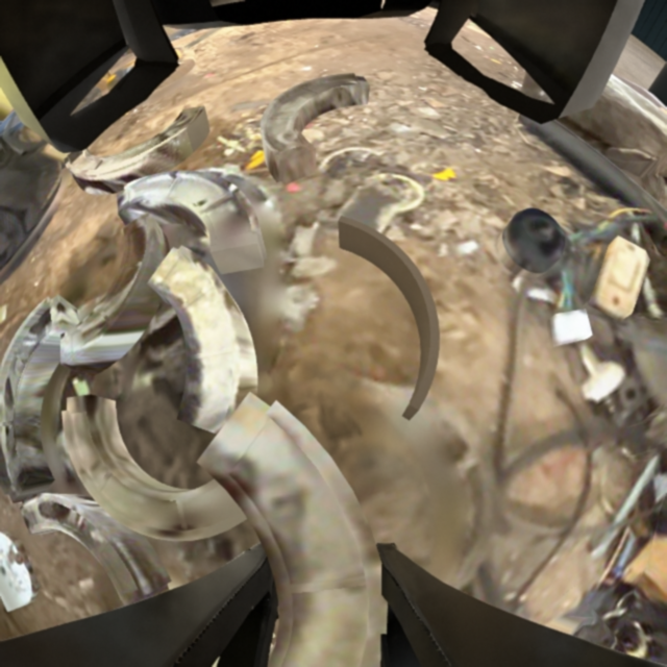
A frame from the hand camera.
1. What is the full left/right, up/down, forward/back move of the jaws toward the curved half ring @ column 159, row 148? Answer in centimeters.
left: 12.0 centimeters, up: 18.6 centimeters, forward: 12.9 centimeters
2. What is the full left/right, up/down, forward/back move of the jaws toward the black knob? Answer in centimeters.
right: 11.3 centimeters, up: 10.8 centimeters, forward: 8.4 centimeters
